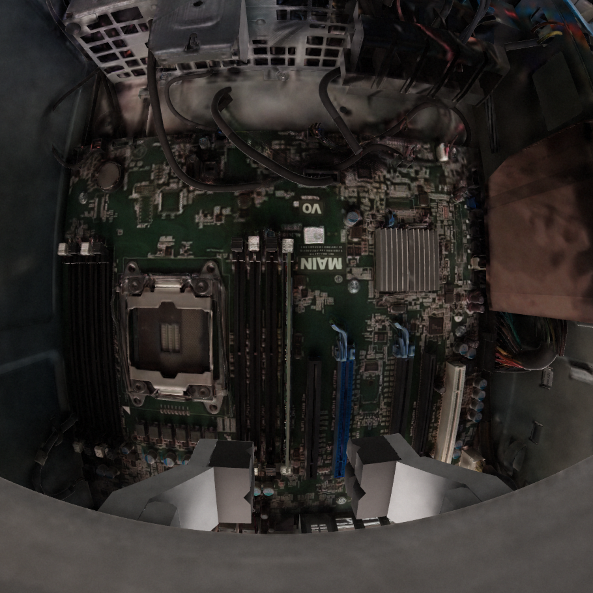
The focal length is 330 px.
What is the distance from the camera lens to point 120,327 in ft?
0.67

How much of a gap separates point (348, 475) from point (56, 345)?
22.0 centimetres

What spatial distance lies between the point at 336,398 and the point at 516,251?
0.487 feet

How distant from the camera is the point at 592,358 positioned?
0.13 metres

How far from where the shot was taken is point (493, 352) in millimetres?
201

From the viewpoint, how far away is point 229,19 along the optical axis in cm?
12.1

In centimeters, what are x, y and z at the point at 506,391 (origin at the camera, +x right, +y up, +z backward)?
(15.7, -7.3, -20.5)

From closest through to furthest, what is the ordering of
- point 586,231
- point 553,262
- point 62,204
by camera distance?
1. point 586,231
2. point 553,262
3. point 62,204

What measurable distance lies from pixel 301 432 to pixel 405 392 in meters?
0.08

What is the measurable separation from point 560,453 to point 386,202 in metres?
0.20

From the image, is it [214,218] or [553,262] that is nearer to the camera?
[553,262]

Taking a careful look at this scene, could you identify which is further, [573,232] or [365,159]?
[365,159]

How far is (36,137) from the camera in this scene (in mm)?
150

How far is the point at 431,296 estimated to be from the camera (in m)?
0.22

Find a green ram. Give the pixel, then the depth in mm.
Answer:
(288, 355), 178 mm

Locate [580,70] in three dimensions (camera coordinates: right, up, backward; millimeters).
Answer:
(163, 119, -101)

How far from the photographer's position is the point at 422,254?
0.677ft

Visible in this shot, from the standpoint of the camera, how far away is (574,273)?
0.12m
